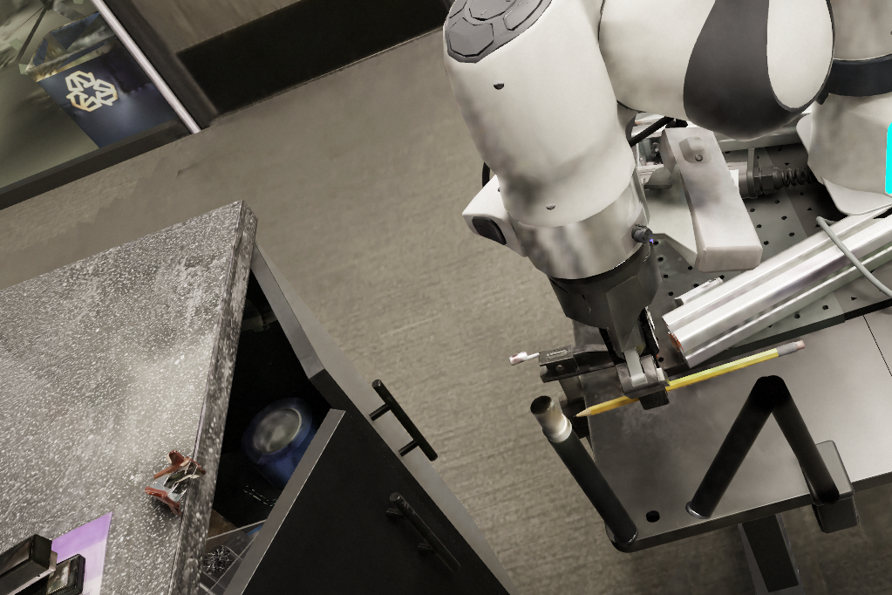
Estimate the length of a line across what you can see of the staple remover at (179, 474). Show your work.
True size ~ 4.2 cm
Edges: (162, 501), (190, 459)
Size in the image = sqrt((190 - 162)**2 + (501 - 459)**2) = 50 px
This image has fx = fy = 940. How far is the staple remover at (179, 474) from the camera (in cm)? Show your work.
Depth = focal length * true size / size in the image = 940 * 4.2 / 50 = 79.0 cm
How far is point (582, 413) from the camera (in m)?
0.755
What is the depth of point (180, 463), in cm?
83.8
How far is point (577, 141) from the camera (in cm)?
52.5
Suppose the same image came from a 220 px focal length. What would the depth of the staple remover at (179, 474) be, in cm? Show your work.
Depth = focal length * true size / size in the image = 220 * 4.2 / 50 = 18.5 cm
